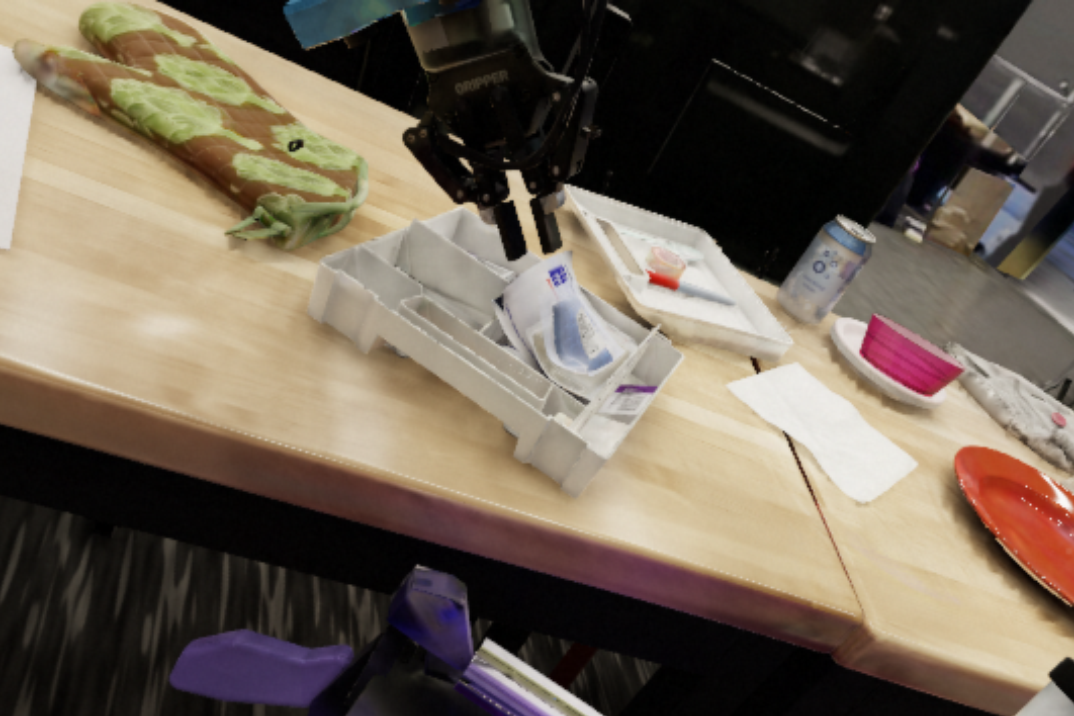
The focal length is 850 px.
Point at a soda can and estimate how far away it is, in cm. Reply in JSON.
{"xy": [803, 296], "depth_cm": 100.0}
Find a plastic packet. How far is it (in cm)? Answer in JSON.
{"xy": [565, 322], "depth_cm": 58.3}
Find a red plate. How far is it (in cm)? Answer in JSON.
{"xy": [1038, 532], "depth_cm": 86.4}
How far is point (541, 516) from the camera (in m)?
0.523
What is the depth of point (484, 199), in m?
0.556
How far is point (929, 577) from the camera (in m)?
0.695
